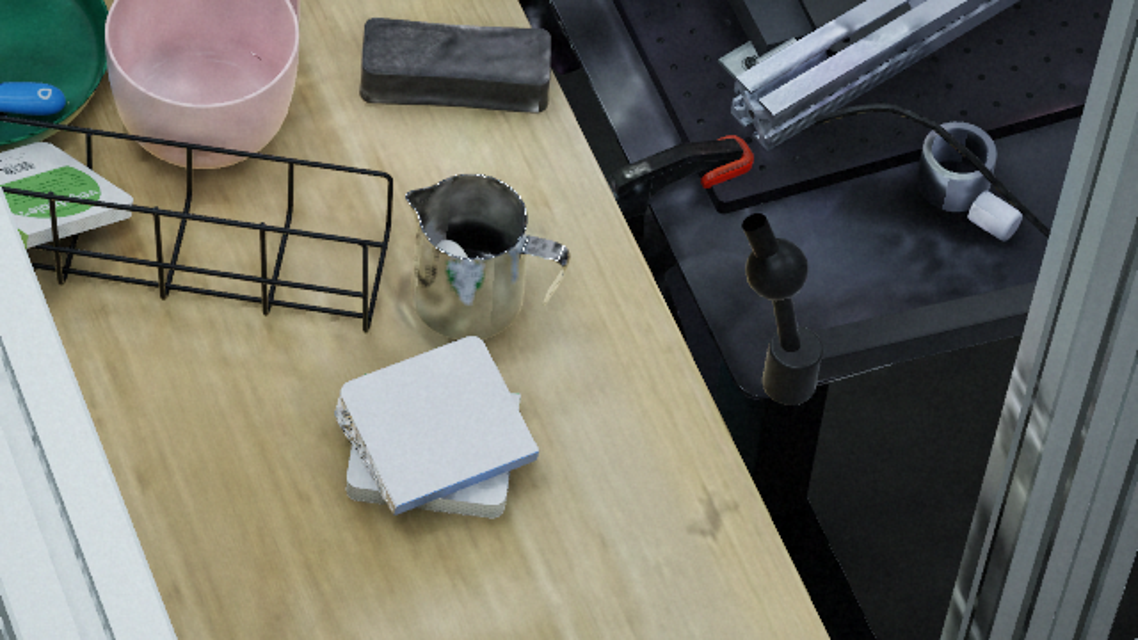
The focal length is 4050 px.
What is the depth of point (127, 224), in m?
2.641
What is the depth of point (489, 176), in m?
2.576
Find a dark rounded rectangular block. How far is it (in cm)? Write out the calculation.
Position in the image: (507, 75)
Endpoints: (361, 59), (550, 72)
Span in pixels = √((550 − 361)² + (72 − 59)²) = 189 px
Physical span ≈ 12.7 cm
Distance = focal length × physical span / span in pixels = 4050 × 12.7 / 189 = 272.1 cm
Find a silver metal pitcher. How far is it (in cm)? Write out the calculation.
Position in the image: (468, 219)
Endpoints: (485, 174), (493, 335)
Span in pixels = √((493 − 485)² + (335 − 174)²) = 161 px
Physical span ≈ 10.6 cm
Distance = focal length × physical span / span in pixels = 4050 × 10.6 / 161 = 266.6 cm
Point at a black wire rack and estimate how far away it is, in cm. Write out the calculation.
Position in the image: (50, 196)
Endpoints: (178, 291), (200, 144)
Span in pixels = √((200 − 178)² + (291 − 144)²) = 149 px
Physical span ≈ 9.7 cm
Distance = focal length × physical span / span in pixels = 4050 × 9.7 / 149 = 263.7 cm
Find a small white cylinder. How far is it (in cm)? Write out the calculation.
Position in the image: (1000, 214)
Endpoints: (974, 202), (1016, 229)
Span in pixels = √((1016 − 974)² + (229 − 202)²) = 50 px
Physical span ≈ 3.5 cm
Distance = focal length × physical span / span in pixels = 4050 × 3.5 / 50 = 283.5 cm
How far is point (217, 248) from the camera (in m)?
2.635
